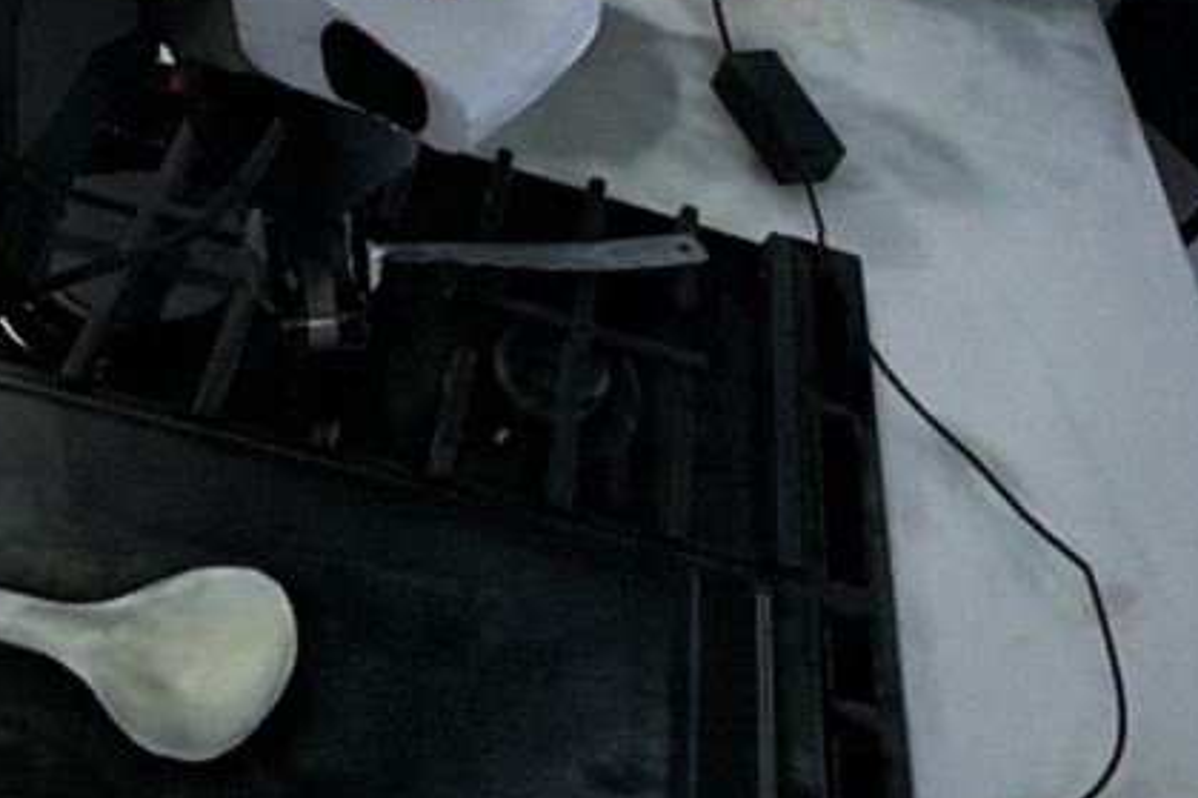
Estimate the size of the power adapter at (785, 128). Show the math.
Actual size ≈ 11.9 cm
Endpoints: (731, 51), (822, 182)
Size in the image = √((822 - 731)² + (182 - 51)²) = 160 px
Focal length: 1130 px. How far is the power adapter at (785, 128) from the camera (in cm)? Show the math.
Distance from the camera = focal length · actual size / size in the image = 1130 · 11.9 / 160 = 84.0 cm
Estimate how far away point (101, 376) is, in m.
0.583
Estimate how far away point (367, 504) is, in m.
0.525
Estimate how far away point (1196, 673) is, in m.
0.652
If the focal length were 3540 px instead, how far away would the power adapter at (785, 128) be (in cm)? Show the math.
Distance from the camera = focal length · actual size / size in the image = 3540 · 11.9 / 160 = 263.3 cm
